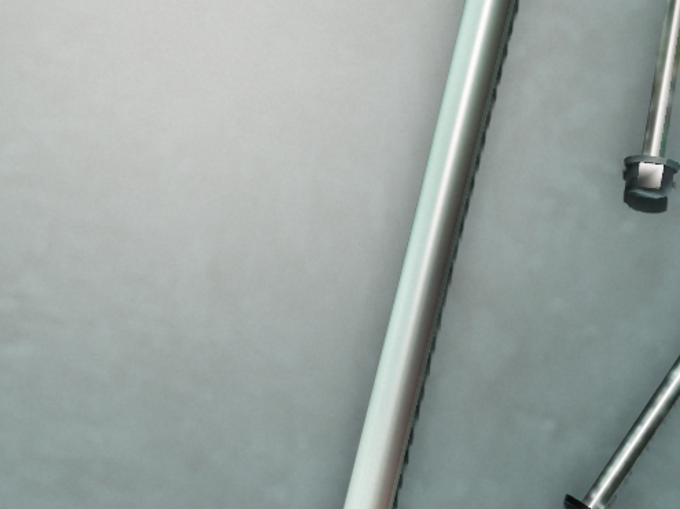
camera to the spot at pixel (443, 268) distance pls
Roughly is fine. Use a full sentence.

The distance between the lens and the spot at pixel (443, 268) is 0.23 m.

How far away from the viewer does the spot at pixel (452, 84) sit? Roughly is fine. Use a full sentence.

The distance between the camera and the spot at pixel (452, 84) comes out to 0.24 m.

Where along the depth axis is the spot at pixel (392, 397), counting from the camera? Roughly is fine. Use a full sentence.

The spot at pixel (392, 397) appears at a camera distance of 0.23 m.

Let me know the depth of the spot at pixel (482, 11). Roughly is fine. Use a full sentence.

The camera is separated from the spot at pixel (482, 11) by 0.24 m.

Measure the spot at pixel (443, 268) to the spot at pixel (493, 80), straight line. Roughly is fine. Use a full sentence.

The spot at pixel (443, 268) and the spot at pixel (493, 80) sit about 0.04 m from each other.

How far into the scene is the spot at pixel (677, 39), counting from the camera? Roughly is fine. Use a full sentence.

The photo places the spot at pixel (677, 39) at a depth of 0.24 m.

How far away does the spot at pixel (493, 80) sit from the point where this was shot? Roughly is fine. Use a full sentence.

The camera sees the spot at pixel (493, 80) at a depth of 0.24 m.

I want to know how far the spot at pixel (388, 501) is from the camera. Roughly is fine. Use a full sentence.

Seen from the camera, the spot at pixel (388, 501) lies at a depth of 0.23 m.

